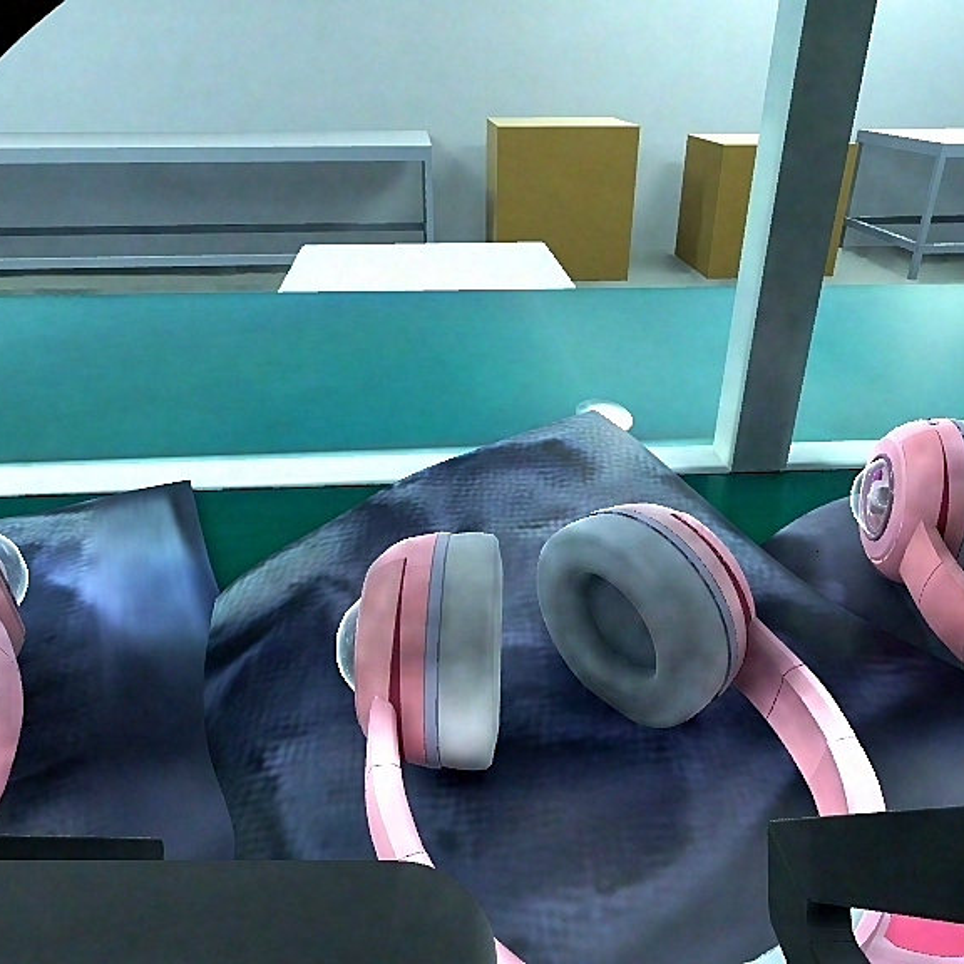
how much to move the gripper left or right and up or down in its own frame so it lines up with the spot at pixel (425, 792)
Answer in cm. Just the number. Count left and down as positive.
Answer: (1.9, 5.1)
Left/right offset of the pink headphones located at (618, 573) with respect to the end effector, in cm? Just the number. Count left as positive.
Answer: -5.4
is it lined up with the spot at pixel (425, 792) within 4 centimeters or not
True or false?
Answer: false
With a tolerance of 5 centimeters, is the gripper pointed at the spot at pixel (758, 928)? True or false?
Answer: false
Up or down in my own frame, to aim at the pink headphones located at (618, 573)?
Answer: up
